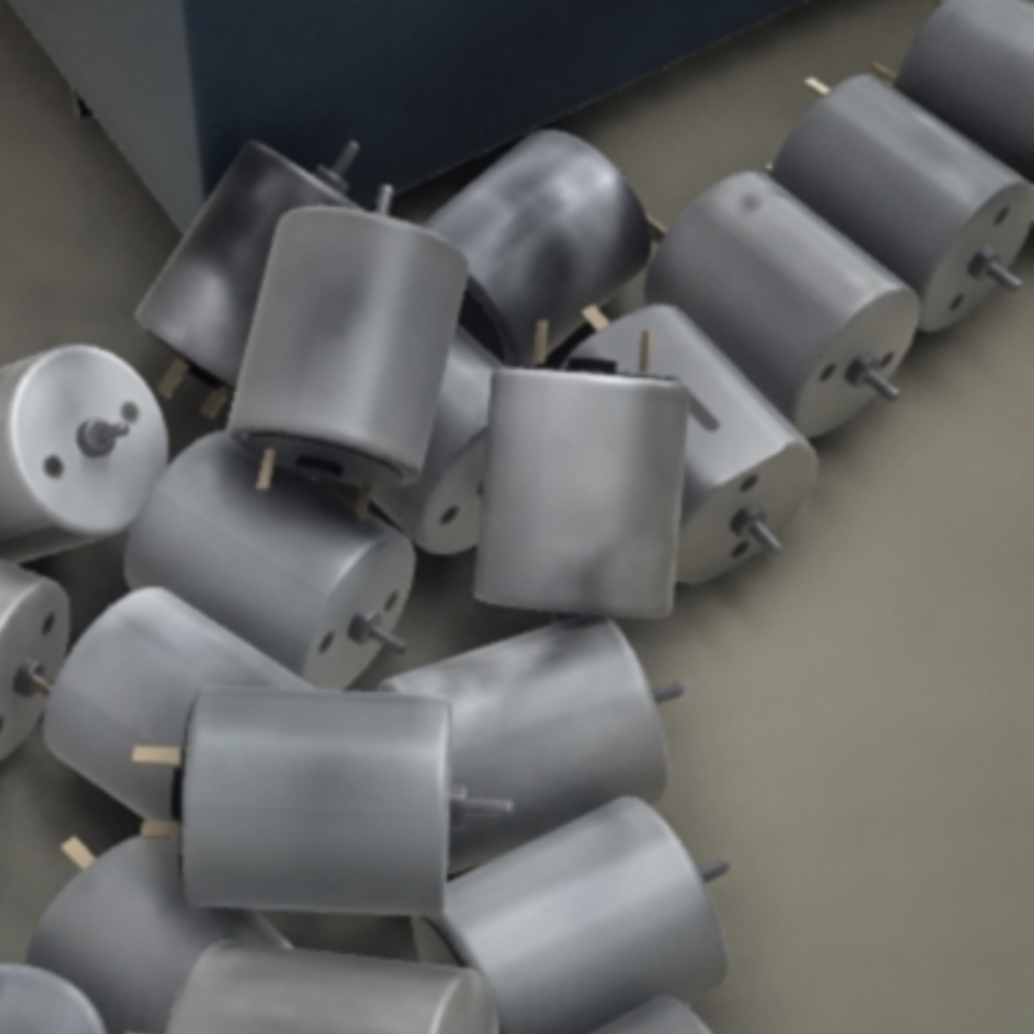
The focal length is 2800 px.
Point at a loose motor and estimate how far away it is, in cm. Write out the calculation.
Position in the image: (271, 842)
Edge pixels: (171, 794), (512, 808)
Span in pixels = √((512 - 171)² + (808 - 794)²) = 341 px
True span ≈ 3.7 cm
Depth = focal length × true span / span in pixels = 2800 × 3.7 / 341 = 30.4 cm
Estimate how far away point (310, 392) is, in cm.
32.6
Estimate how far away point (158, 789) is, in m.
0.323
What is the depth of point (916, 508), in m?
0.363
